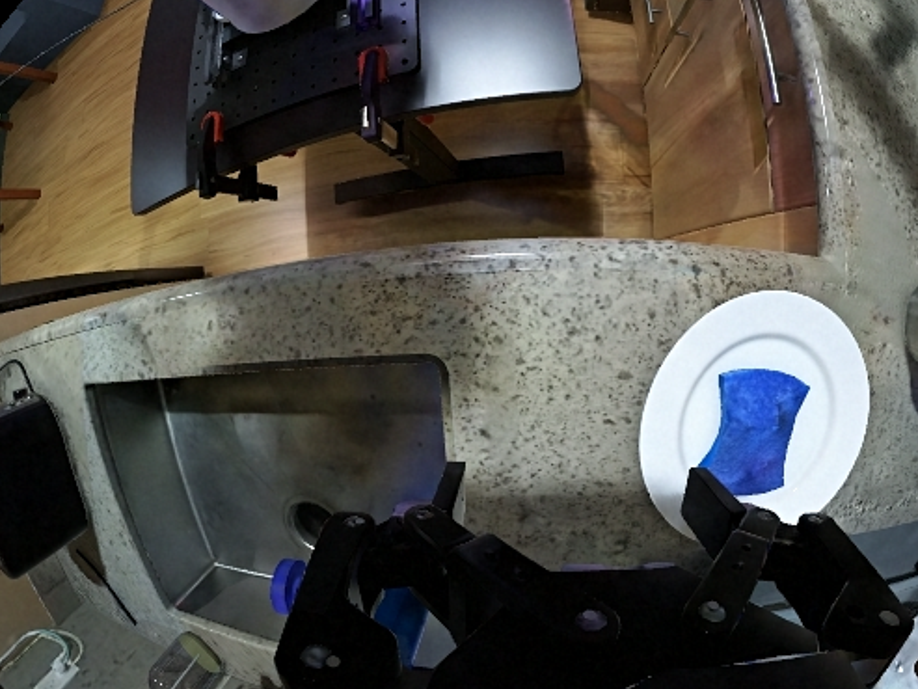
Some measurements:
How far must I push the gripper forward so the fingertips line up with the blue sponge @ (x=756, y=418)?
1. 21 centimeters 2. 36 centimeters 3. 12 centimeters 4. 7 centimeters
3
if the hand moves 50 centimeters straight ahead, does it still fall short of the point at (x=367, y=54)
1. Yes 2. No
2
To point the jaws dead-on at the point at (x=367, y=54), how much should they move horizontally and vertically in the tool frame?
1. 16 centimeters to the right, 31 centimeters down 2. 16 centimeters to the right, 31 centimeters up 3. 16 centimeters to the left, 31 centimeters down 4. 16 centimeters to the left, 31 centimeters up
4
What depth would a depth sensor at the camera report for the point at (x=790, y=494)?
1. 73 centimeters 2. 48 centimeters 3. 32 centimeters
3
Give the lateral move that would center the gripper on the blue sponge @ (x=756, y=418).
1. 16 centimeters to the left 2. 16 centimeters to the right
2
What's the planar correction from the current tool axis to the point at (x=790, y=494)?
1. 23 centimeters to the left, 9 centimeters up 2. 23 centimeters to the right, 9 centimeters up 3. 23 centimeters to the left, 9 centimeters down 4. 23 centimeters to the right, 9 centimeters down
4
